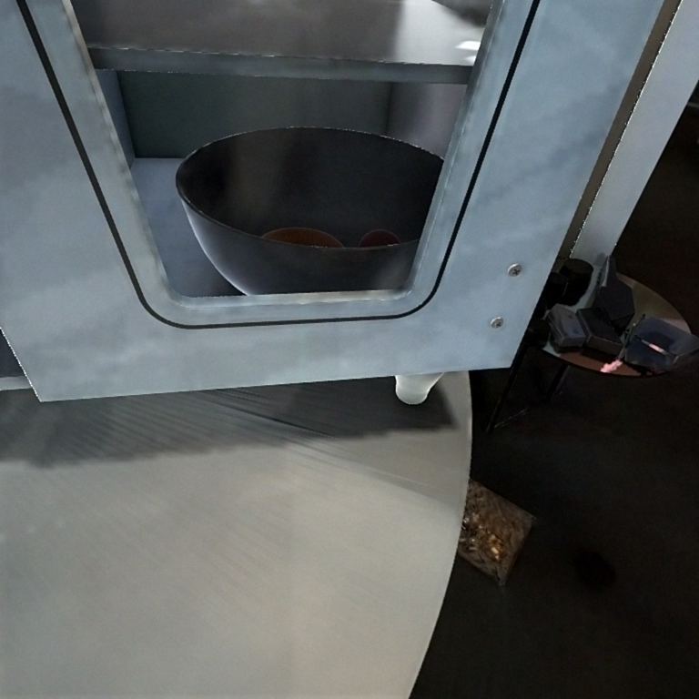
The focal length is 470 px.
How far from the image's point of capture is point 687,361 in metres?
0.960

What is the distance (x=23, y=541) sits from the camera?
0.804 feet

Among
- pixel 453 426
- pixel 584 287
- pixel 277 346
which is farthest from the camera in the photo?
pixel 584 287

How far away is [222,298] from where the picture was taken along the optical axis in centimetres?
21.9

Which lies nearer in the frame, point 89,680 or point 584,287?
point 89,680

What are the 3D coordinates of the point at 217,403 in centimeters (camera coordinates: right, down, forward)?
(-9.1, 3.7, 32.4)

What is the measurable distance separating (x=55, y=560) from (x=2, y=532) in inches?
1.41

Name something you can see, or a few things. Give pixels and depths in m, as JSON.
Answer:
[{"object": "black angular block", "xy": [610, 339], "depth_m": 0.993}, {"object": "short black cylinder", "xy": [573, 270], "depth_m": 1.153}, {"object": "dark blue-grey angular block", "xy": [690, 353], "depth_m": 0.948}]

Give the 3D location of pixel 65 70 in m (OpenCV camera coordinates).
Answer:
(-0.087, -0.086, 0.145)

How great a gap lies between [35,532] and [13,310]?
0.416ft

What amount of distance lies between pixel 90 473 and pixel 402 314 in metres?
0.204

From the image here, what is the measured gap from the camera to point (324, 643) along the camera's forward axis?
0.221 meters

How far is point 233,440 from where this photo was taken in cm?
30.2

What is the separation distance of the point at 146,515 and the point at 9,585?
0.066 meters

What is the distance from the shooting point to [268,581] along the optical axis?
0.787 feet

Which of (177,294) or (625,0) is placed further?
(177,294)

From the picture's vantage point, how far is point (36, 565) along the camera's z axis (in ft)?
0.777

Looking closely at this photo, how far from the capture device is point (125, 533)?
0.828 feet
